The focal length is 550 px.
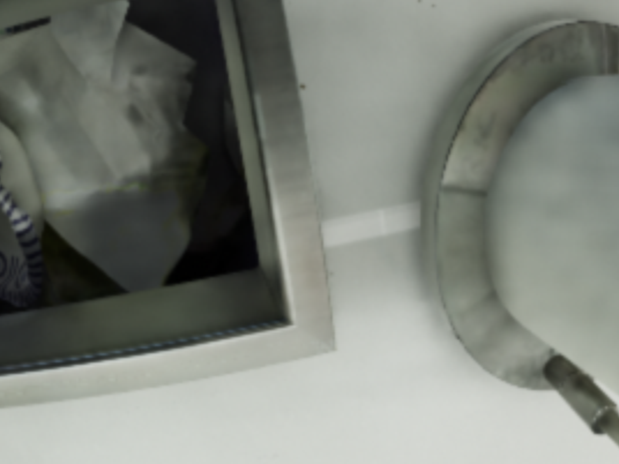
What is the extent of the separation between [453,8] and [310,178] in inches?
3.62

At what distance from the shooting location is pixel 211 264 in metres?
0.505

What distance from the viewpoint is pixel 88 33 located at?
308 mm

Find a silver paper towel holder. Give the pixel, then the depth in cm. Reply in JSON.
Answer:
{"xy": [502, 100], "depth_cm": 20.4}

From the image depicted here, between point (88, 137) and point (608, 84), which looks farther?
point (88, 137)

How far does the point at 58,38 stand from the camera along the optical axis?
31.1 cm

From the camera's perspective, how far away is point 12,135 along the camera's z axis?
13.33 inches

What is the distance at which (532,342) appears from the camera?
0.233 m

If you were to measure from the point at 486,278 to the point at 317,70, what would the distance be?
0.106m

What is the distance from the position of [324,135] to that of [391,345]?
0.310 ft

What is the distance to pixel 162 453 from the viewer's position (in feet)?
0.739

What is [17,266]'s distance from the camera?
0.387 metres

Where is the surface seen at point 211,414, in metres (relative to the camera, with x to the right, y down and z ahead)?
(-0.040, 0.078, 0.225)

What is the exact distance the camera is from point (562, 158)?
0.565 feet

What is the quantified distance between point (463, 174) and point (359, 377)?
0.317ft

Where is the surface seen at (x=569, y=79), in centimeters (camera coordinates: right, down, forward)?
(11.0, -6.1, 20.9)
